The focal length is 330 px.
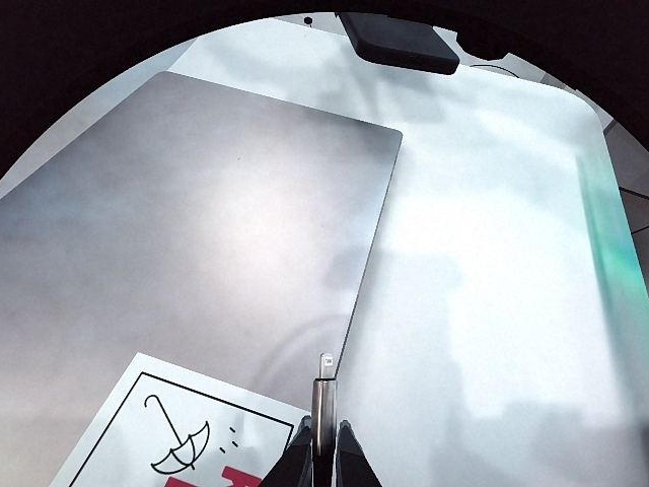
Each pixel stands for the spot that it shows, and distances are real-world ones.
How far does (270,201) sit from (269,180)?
2.0 centimetres

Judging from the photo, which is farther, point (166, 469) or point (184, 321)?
point (184, 321)

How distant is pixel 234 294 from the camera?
182mm

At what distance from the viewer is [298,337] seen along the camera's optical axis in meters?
0.170

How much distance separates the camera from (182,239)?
200 mm

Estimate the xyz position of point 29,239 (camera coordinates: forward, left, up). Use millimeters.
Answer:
(195, 167, 2)

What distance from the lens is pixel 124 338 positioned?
166 millimetres

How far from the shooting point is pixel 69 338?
16.5 cm

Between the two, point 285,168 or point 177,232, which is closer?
point 177,232

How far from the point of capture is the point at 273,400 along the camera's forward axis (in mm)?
152

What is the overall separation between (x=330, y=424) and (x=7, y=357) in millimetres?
161

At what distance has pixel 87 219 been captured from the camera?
20.5cm

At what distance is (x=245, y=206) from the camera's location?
218 mm

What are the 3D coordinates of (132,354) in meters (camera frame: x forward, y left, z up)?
(0.162, 0.092, -0.053)

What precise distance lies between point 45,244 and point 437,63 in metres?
0.275

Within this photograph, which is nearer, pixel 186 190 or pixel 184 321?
pixel 184 321

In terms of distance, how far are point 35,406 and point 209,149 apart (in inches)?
6.92
